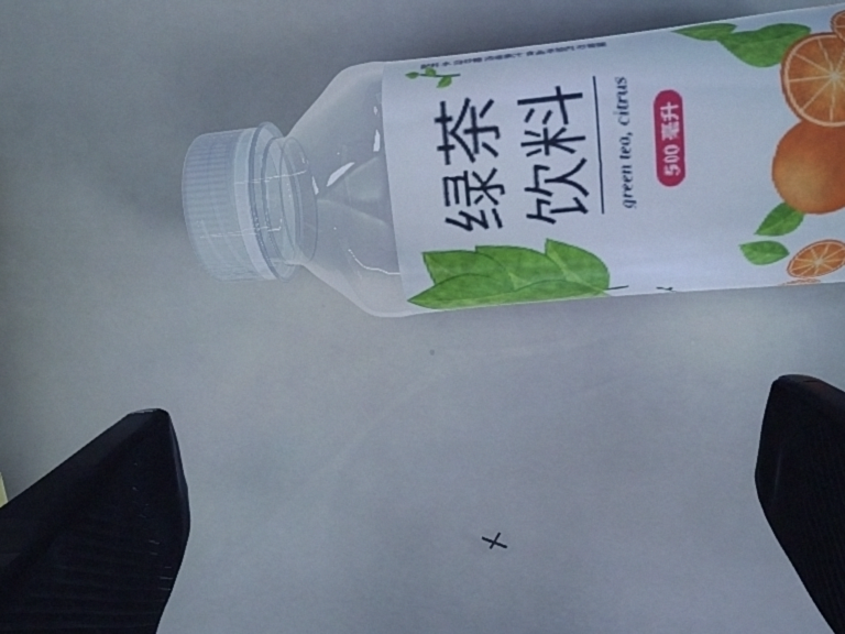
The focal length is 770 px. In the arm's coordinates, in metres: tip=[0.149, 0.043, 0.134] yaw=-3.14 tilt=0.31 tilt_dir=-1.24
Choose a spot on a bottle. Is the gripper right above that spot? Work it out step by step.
Bottle: at (633, 149)
Going straight down, the gripper lands at: (484, 324)
Error right in the image ≈ 0.035 m
Error up in the image ≈ 0.047 m
Image right, in the arm's axes = (cos(yaw), sin(yaw)) = (cos(-3.14), sin(-3.14)) = (-1.000, -0.002)
Image up, in the arm's axes = (-sin(yaw), cos(yaw)) = (0.002, -1.000)
Move = error right * image right + error up * image up = 0.035 * (-1.000, -0.002) + 0.047 * (0.002, -1.000) = (-0.035, -0.047) m
New position = tip + move = (0.149, 0.043) + (-0.035, -0.047) = (0.114, -0.004) m
Distance to move = sqrt((-0.035)^2 + (-0.047)^2) = 0.059 m
Lined up (within 0.02 m)? 0.059 >= 0.02, so no
